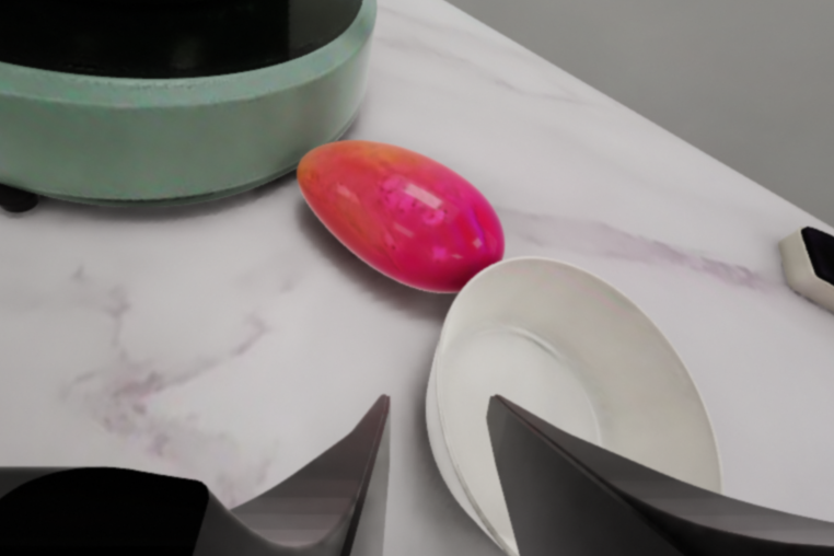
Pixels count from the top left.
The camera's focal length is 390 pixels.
Compute the distance along the gripper's forward axis from the finger tips to the spot at (82, 192).
[a] 82 millimeters
[b] 55 millimeters
Answer: [a] 82 millimeters
Compute the distance along the gripper's forward axis from the finger tips to the spot at (597, 393).
[a] 52 millimeters
[b] 85 millimeters
Answer: [a] 52 millimeters
Compute the distance along the gripper's forward axis from the finger tips to the spot at (221, 47).
[a] 80 millimeters
[b] 120 millimeters
Answer: [b] 120 millimeters
Right or left: which way to slide the gripper toward the spot at (597, 393)?
[a] right
[b] left
Answer: [a] right
How far sideways must you move the gripper to be aligned with the spot at (82, 192)?
[a] right by 150 millimeters
[b] left by 150 millimeters
Answer: [b] left by 150 millimeters
